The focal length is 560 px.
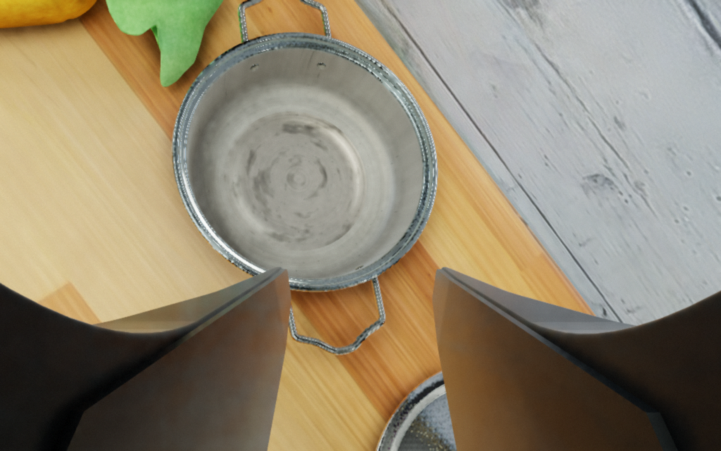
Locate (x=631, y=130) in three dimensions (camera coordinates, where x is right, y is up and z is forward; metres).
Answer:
(0.094, 0.033, 0.193)

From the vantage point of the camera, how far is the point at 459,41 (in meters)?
0.229

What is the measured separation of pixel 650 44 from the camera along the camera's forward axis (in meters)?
0.170

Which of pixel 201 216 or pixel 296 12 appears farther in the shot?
pixel 296 12

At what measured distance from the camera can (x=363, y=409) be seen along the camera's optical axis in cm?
22.2

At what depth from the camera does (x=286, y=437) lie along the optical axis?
210 millimetres

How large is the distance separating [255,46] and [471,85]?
0.303 ft

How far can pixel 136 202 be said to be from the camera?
212 millimetres

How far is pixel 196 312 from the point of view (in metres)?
0.074

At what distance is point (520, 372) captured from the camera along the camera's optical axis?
0.068 meters

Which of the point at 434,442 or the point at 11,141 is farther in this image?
the point at 434,442

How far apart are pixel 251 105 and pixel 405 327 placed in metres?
0.113

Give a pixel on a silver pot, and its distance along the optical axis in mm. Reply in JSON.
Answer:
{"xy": [267, 144], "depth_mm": 230}

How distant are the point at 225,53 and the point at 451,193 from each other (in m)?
0.115

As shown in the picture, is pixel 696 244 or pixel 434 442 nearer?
pixel 696 244

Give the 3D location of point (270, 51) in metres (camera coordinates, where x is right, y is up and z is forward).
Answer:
(-0.034, 0.066, 0.211)

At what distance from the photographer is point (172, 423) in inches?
2.27

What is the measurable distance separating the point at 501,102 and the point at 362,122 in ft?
0.196
